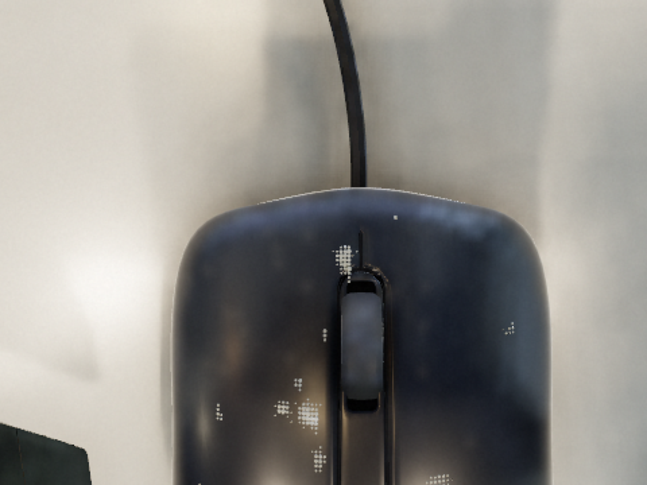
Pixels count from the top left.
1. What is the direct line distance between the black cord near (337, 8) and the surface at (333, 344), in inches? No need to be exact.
2 inches.
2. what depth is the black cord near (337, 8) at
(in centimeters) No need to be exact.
9 centimeters.
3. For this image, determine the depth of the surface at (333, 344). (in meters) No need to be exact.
0.07 meters.
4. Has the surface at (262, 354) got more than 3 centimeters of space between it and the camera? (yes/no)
Yes.
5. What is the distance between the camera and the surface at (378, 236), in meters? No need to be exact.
0.08 meters.
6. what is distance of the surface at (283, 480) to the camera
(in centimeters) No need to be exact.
7 centimeters.
